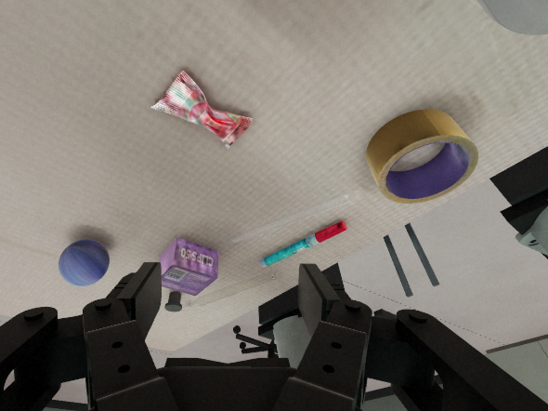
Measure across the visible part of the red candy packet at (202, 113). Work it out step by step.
Actual size ≈ 8.2 cm
Edge pixels: (168, 90), (237, 137)
Size in the image = sqrt((237 - 168)^2 + (137 - 90)^2) = 83 px
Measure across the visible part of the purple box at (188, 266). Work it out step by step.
Actual size ≈ 7.9 cm
Edge pixels: (180, 291), (196, 243)
Size in the image = sqrt((196 - 180)^2 + (291 - 243)^2) = 51 px
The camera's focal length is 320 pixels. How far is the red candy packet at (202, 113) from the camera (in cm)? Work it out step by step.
Distance = focal length * actual size / size in the image = 320 * 8.2 / 83 = 31.6 cm
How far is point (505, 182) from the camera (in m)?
0.427
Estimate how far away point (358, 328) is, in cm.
9.2
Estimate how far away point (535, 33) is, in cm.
10.1
